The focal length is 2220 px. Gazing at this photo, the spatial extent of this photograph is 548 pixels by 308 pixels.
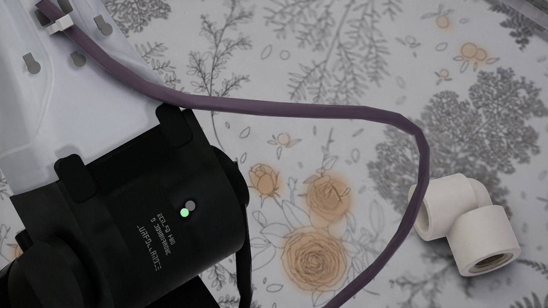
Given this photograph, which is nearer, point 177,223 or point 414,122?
point 177,223

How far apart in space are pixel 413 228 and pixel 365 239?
0.03 metres

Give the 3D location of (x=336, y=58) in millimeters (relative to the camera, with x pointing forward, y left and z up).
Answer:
(1336, -38, 58)

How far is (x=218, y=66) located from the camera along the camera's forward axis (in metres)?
1.31

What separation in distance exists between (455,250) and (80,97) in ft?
1.52

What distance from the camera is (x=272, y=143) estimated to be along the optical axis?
1.30 meters

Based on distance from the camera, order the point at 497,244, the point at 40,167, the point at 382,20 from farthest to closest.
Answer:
the point at 382,20 → the point at 497,244 → the point at 40,167

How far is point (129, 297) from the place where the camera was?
868 mm

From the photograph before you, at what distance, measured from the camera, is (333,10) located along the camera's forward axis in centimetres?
134.9

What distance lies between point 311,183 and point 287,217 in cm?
2.7

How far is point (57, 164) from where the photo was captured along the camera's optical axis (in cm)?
85.3

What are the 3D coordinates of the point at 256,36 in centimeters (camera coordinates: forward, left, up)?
(132.8, 1.0, 7.1)

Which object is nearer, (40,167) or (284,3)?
(40,167)

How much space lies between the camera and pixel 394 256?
129.2 cm

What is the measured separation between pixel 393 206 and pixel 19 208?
442 mm

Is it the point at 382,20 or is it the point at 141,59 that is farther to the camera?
the point at 382,20

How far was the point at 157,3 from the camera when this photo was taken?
51.95 inches

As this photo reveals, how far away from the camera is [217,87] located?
1.31 meters

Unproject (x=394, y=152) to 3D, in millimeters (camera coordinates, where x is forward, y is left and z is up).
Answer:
(1320, -72, 1)

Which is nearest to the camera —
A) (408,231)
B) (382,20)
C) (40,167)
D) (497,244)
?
(40,167)

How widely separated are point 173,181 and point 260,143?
426 mm

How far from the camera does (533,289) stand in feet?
4.29

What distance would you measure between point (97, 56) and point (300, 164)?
451 millimetres
